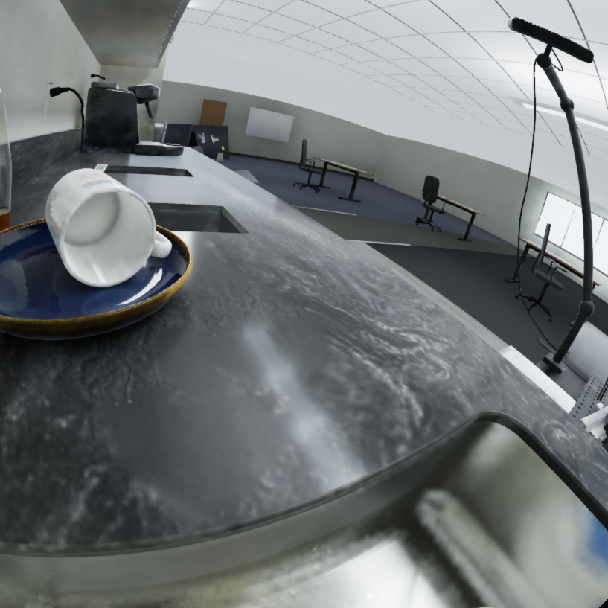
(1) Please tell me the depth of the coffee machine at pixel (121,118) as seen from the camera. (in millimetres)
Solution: 917 millimetres.
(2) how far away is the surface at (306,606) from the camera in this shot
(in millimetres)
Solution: 173 millimetres.
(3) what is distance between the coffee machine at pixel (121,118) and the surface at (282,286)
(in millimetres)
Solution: 1134 millimetres.
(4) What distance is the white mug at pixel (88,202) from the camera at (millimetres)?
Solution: 239 millimetres.
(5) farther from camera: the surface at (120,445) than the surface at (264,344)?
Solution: No.
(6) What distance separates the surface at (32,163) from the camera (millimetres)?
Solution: 467 millimetres.
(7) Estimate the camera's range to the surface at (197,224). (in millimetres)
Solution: 541 millimetres.
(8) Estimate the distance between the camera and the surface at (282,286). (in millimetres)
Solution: 321 millimetres.
